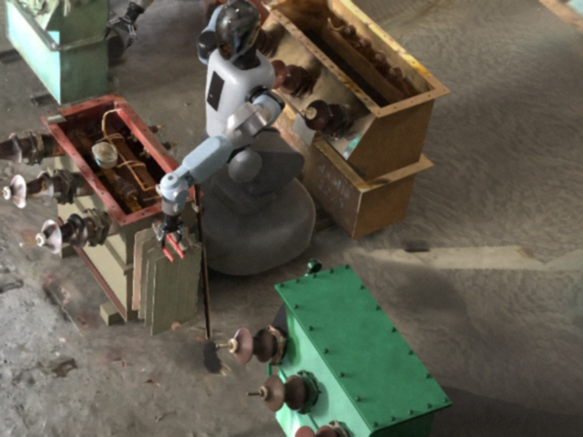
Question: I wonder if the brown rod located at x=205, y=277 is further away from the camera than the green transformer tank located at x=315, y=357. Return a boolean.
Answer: True

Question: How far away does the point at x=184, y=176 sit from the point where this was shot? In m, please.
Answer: Roughly 4.10 m.

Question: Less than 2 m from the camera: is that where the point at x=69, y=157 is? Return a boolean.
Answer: False

